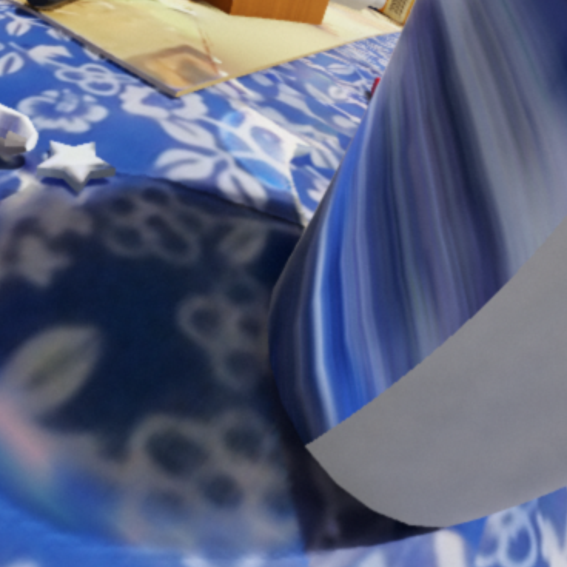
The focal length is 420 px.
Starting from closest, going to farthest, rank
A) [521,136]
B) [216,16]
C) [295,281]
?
[521,136] → [295,281] → [216,16]

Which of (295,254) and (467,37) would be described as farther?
(295,254)

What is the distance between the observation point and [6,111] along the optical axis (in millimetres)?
55

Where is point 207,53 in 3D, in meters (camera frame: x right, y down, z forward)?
(-0.024, -0.077, 0.122)

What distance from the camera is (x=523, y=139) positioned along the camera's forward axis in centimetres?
2.2

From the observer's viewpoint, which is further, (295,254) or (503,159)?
(295,254)

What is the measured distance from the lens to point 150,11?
0.447ft

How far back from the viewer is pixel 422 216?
0.031 meters

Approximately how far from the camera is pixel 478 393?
0.030 metres

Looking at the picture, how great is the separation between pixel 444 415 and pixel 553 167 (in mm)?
21

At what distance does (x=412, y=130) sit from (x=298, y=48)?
0.532ft

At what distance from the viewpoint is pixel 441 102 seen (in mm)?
27

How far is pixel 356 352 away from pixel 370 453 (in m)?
0.012

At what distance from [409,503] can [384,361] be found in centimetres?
2.0

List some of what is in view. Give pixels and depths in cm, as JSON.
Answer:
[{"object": "small white star", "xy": [85, 161], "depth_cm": 6.6}]

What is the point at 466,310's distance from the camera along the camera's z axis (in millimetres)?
29

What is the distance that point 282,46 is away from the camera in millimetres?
158

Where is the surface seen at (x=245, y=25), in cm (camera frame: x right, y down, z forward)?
(-1.4, -11.8, 16.4)
